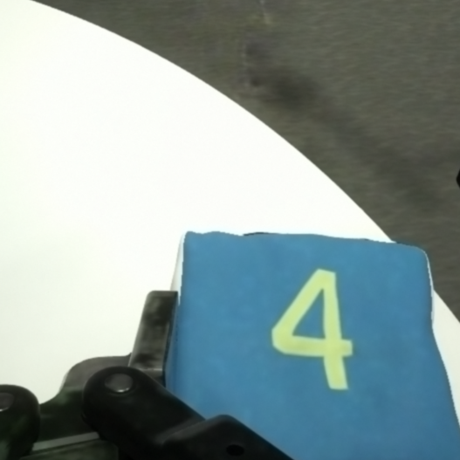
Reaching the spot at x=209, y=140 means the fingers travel 3.9 cm left, 0.2 cm up and 19.8 cm forward.
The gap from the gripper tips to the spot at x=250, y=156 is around 18.8 cm.
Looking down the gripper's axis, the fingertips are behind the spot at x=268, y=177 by 17.4 cm.
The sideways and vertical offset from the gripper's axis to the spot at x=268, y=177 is 0.9 cm left and 1.3 cm down.
